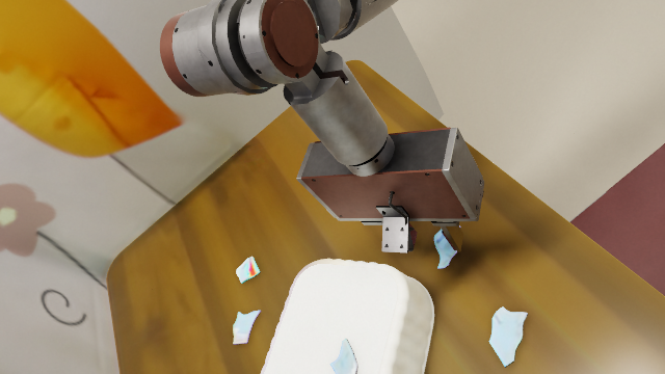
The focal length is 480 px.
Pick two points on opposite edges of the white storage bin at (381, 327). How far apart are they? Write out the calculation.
Actual size ≈ 16.9 cm
Opposite edges: (280, 316), (434, 316)
Size in pixels = 434 - 280 = 154 px
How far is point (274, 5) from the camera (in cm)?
31.1
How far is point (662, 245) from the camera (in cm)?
84.8
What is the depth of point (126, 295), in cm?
81.1
